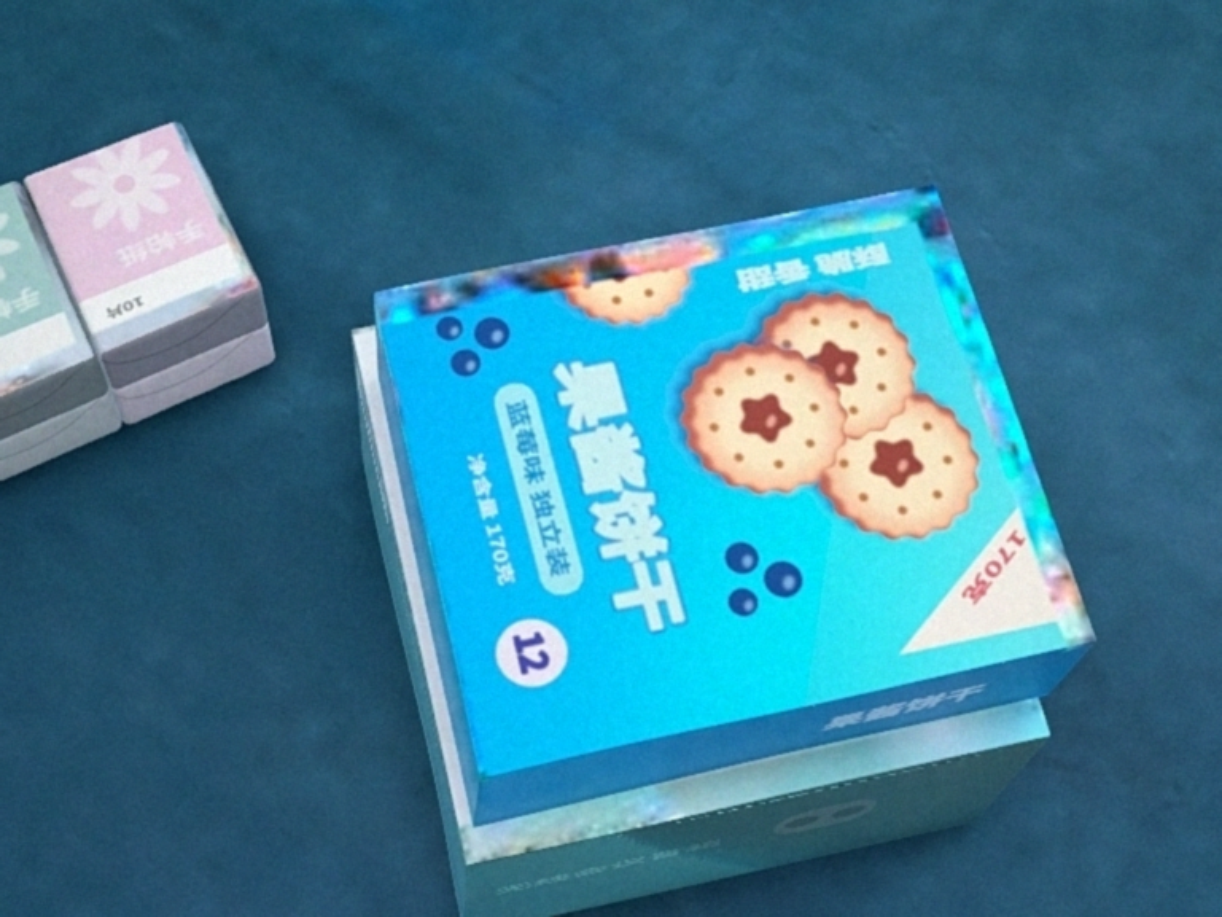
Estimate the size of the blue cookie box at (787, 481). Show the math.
Physical size ~ 16.4 cm
Edge pixels: (415, 561), (1022, 431)
Size in the image = sqrt((1022 - 415)**2 + (561 - 431)**2) = 621 px
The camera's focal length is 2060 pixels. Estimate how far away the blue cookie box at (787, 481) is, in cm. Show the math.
Depth = focal length * physical size / size in the image = 2060 * 16.4 / 621 = 54.4 cm
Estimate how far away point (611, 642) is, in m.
0.515
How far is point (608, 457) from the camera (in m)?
0.535
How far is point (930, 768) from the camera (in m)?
0.561
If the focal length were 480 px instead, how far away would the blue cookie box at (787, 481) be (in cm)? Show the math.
Depth = focal length * physical size / size in the image = 480 * 16.4 / 621 = 12.7 cm
